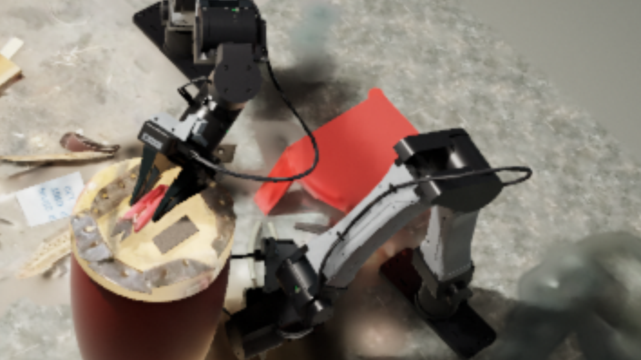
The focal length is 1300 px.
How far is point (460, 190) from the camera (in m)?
1.588
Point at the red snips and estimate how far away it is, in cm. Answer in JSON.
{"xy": [138, 210], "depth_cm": 155.1}
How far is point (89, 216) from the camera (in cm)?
155.0
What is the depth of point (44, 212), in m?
1.947
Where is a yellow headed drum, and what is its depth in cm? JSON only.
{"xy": [176, 306], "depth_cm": 155.7}
